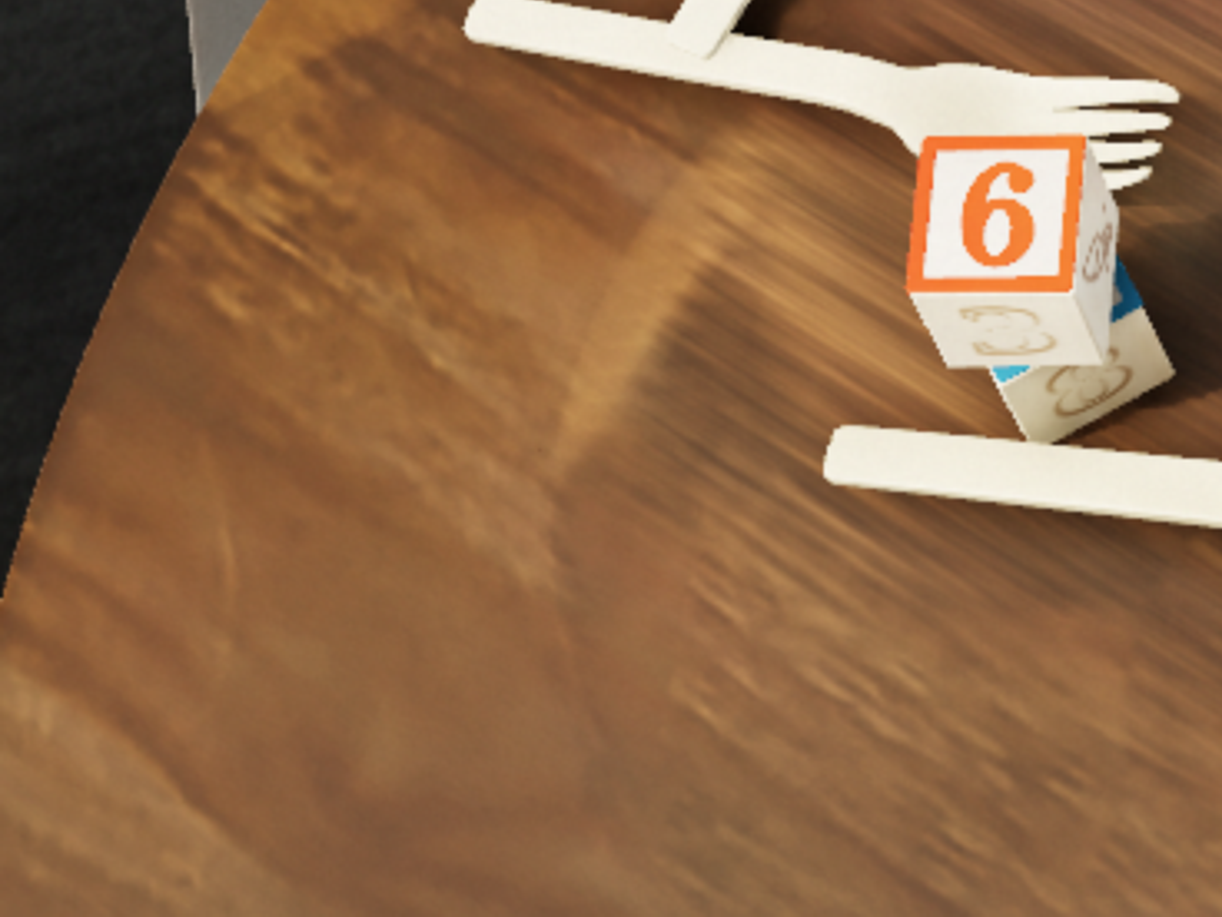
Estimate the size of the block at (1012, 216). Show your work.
Real size ≈ 4.1 cm
Edge pixels: (1012, 137), (1012, 364)
Size in the image = 364 - 137 = 227 px
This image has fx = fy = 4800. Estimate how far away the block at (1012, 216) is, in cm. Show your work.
Distance from the camera = focal length · real size / size in the image = 4800 · 4.1 / 227 = 86.7 cm
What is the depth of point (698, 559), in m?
0.859
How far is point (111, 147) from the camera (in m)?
2.224
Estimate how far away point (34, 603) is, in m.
0.886
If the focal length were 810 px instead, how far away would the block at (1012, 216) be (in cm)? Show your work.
Distance from the camera = focal length · real size / size in the image = 810 · 4.1 / 227 = 14.6 cm
